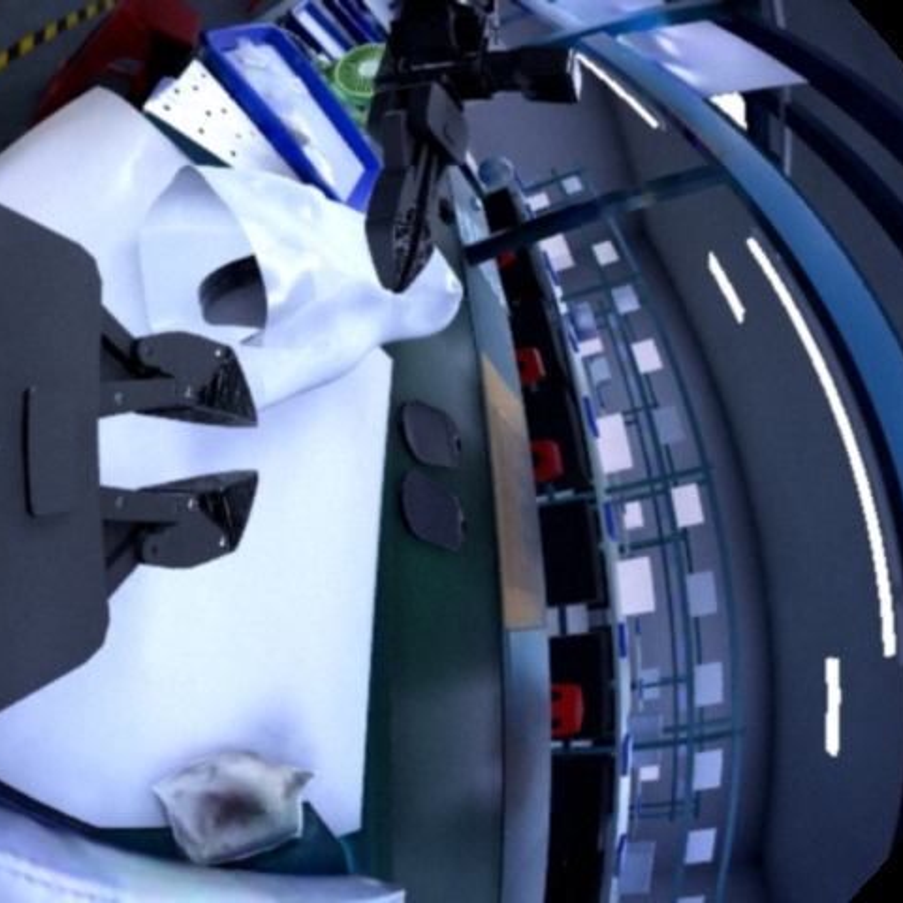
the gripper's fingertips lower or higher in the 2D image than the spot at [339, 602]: Higher.
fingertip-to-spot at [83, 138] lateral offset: 184 millimetres left.
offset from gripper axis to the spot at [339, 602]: 4 millimetres left, 143 millimetres down.
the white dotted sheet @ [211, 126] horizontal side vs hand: Left.
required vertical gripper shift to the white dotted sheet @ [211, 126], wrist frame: 350 millimetres up.
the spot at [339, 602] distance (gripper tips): 232 millimetres.
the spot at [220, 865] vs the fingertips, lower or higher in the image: Lower.
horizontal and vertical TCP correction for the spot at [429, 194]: 83 millimetres right, 204 millimetres up.
